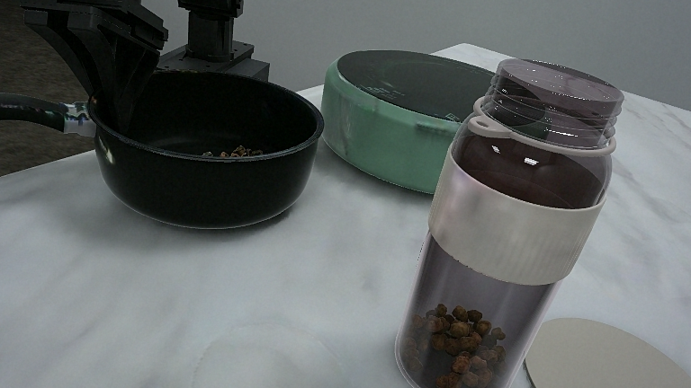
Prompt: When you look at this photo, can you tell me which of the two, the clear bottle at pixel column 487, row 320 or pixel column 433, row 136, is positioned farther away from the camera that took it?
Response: Comparing how far the clear bottle at pixel column 487, row 320 and pixel column 433, row 136 are from the camera, the farther is pixel column 433, row 136.

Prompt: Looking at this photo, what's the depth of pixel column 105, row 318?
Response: From the lens, pixel column 105, row 318 is about 33.4 centimeters away.

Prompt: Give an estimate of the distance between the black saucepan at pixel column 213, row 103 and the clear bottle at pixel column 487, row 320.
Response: Between the black saucepan at pixel column 213, row 103 and the clear bottle at pixel column 487, row 320, the distance is 37.6 centimeters.

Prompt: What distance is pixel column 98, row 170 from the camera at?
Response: In this image, the depth of pixel column 98, row 170 is roughly 48.3 centimeters.

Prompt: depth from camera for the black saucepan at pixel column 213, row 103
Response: Looking through the camera, the black saucepan at pixel column 213, row 103 is about 54.8 centimeters away.

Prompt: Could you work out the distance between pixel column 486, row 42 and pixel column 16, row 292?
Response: As the crow flies, pixel column 486, row 42 to pixel column 16, row 292 is 183.3 centimeters.

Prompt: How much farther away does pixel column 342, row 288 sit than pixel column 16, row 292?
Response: Seen from the camera, pixel column 342, row 288 lies further off than pixel column 16, row 292 by about 5.8 centimeters.

